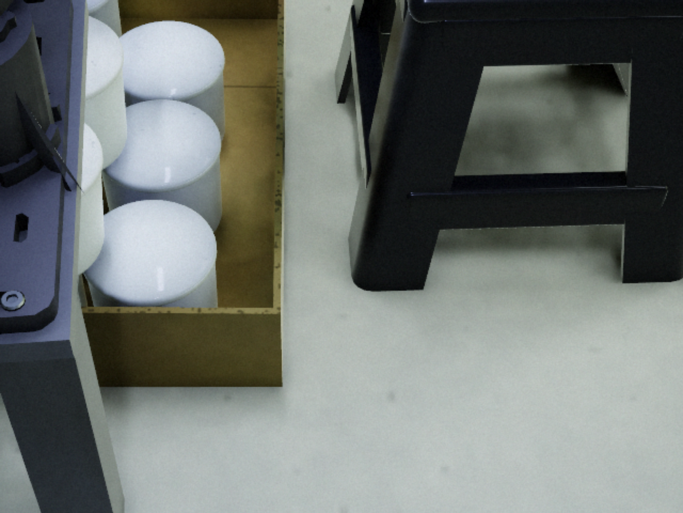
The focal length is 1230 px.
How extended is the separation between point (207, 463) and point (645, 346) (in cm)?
33.1

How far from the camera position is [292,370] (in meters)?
0.889

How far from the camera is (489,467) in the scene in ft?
2.762

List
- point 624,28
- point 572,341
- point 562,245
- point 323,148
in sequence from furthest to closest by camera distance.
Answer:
point 323,148, point 562,245, point 572,341, point 624,28

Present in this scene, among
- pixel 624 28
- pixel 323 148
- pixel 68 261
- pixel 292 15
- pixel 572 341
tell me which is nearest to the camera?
pixel 68 261

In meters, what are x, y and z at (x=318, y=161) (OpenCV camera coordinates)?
(-0.019, -0.078, 1.024)

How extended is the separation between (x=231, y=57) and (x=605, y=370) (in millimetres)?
439

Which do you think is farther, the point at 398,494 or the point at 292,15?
the point at 292,15

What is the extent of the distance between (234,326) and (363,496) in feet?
0.468

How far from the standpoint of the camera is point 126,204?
87.2 centimetres

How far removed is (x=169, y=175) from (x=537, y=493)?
341 mm

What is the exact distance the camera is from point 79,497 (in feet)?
2.396

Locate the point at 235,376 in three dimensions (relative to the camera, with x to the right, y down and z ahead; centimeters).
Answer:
(-7.5, 8.5, 86.8)

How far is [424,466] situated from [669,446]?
0.172 m

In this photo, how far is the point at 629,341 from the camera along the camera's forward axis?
0.913 m

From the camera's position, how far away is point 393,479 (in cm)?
83.4

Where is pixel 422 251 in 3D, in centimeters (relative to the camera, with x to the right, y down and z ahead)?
(6.0, -0.4, 91.3)

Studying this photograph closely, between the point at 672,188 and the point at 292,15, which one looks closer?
the point at 672,188

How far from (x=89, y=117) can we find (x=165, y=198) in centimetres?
9.0

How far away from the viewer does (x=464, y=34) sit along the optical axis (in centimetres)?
78.8

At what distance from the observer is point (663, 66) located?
0.815m

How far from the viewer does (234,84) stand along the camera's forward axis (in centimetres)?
107.5
